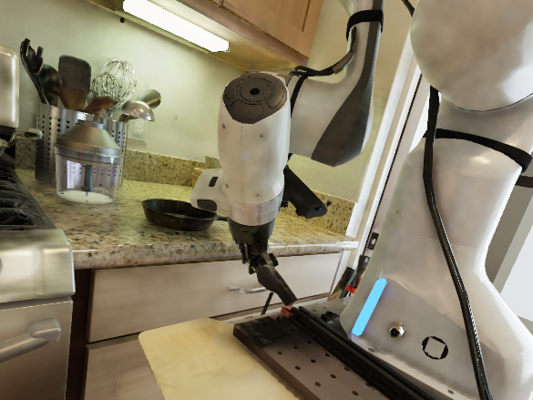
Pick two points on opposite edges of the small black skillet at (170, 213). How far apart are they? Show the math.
True size ≈ 13.9 cm
Edges: (143, 209), (214, 221)
Size in the image = sqrt((214 - 143)^2 + (221 - 209)^2) = 72 px
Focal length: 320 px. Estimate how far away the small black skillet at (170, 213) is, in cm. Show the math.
Distance from the camera = focal length * true size / size in the image = 320 * 13.9 / 72 = 61.8 cm
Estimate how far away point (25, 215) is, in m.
0.475
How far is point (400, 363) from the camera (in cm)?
33.8
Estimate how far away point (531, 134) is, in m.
0.329
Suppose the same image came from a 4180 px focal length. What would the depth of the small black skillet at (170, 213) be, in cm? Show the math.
Distance from the camera = focal length * true size / size in the image = 4180 * 13.9 / 72 = 807.0 cm
